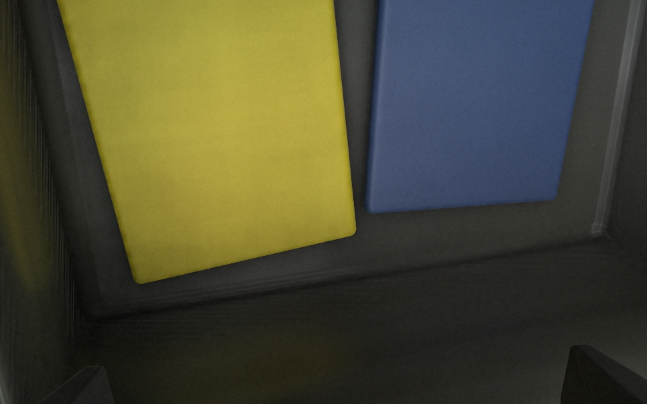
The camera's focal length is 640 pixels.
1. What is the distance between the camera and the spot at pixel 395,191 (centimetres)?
20 cm
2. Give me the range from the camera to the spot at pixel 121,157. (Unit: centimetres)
17 cm
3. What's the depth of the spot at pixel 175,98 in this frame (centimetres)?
17 cm
